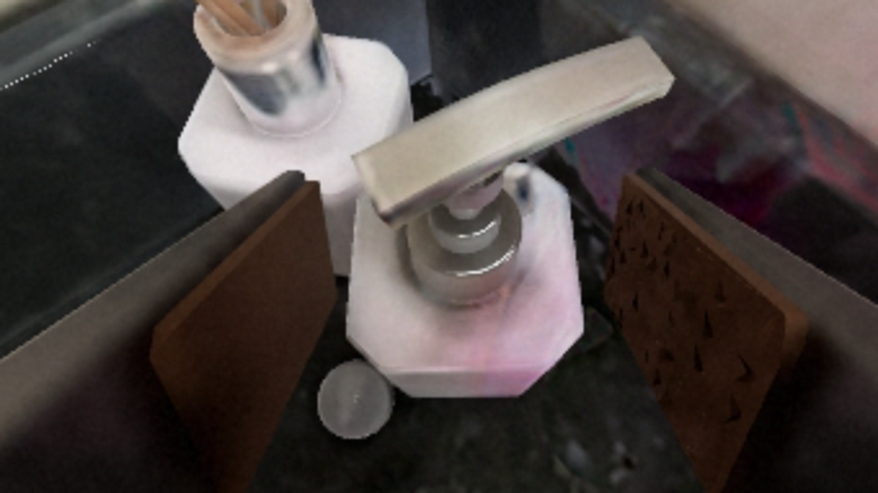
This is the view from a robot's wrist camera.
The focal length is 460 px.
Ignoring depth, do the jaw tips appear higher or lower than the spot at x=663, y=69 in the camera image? lower
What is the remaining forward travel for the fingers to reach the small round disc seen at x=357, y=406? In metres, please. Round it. 0.04 m
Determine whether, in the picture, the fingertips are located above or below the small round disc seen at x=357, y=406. above
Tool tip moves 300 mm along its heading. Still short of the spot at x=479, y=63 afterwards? no
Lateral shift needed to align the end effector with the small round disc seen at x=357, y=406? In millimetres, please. 39 mm to the left
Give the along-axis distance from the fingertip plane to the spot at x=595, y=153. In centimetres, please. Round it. 9 cm
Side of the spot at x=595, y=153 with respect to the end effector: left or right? right
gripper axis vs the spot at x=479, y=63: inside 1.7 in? yes
